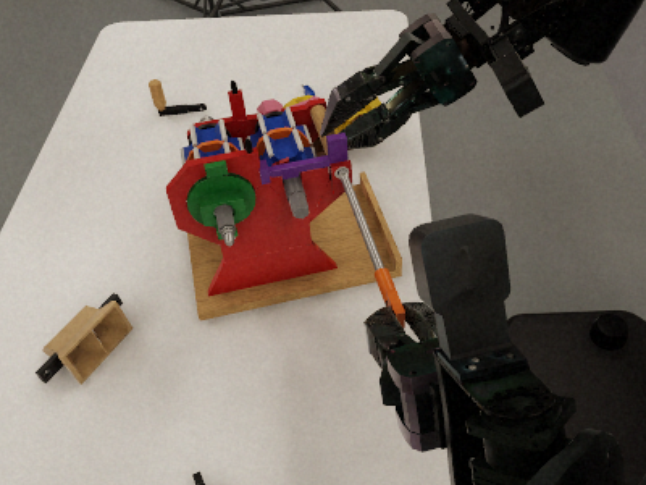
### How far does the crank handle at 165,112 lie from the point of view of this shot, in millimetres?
about 1123 mm

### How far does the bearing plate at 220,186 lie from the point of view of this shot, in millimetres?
about 713 mm

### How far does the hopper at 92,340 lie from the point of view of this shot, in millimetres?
about 780 mm

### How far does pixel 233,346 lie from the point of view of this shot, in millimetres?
about 794 mm

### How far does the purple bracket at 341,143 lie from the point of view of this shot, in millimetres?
about 714 mm

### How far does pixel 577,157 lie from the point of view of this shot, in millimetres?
about 2170 mm

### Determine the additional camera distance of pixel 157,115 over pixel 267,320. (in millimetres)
about 314 mm

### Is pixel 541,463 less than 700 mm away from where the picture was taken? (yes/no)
yes

